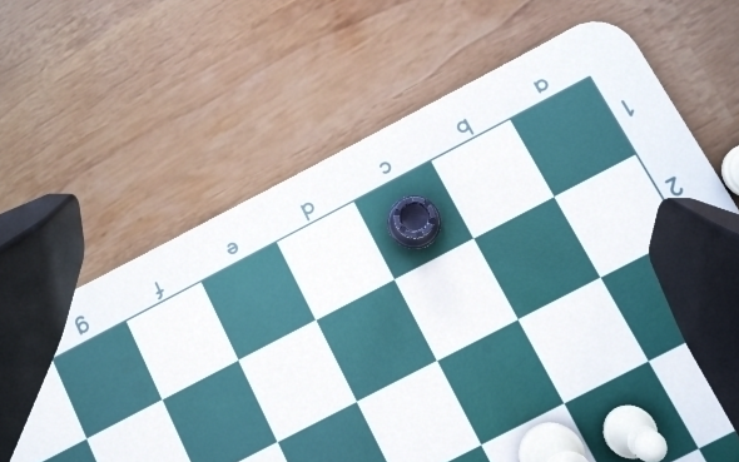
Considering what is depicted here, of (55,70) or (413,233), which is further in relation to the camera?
(55,70)

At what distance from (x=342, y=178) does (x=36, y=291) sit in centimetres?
24.0

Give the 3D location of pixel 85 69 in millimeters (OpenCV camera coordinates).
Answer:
(-134, -77, 340)

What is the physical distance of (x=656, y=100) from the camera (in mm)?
323

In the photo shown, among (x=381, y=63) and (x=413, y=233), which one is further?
(x=381, y=63)

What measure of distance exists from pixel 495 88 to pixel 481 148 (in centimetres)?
2.7

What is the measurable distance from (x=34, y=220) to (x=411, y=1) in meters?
0.269

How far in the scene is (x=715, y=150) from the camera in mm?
323

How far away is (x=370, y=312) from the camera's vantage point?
1.066 feet

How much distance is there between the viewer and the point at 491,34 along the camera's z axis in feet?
1.085

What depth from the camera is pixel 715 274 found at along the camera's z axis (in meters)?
0.101

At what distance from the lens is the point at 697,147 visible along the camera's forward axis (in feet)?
1.054

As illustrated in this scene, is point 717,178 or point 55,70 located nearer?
point 717,178

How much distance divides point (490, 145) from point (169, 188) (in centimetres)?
14.5

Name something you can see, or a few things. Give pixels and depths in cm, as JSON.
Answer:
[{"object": "black rook", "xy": [412, 218], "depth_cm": 29.4}]

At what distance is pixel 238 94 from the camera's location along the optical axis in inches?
13.21

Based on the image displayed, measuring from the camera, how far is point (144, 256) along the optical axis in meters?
0.331

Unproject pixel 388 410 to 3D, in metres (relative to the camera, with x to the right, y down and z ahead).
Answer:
(0.008, 0.075, 0.322)
